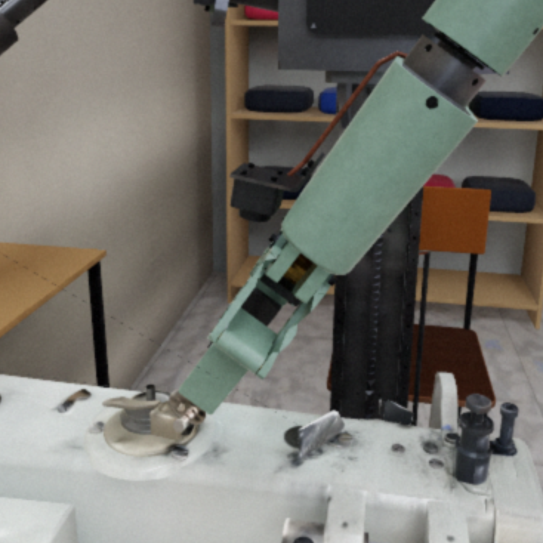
Measured in 3D, the distance from the point at <404, 240> to the point at <113, 163> is 4.0 ft.
Measured in 3D, the distance from the point at <61, 200> to the point at <341, 512> is 5.0 ft.
Measured in 3D, the distance from the point at <17, 15> to the point at <54, 133> is 3.0 ft.
The depth at the point at <341, 512> is 1.1 ft.
The distance between the lens and the point at <113, 163> is 6.6 ft.
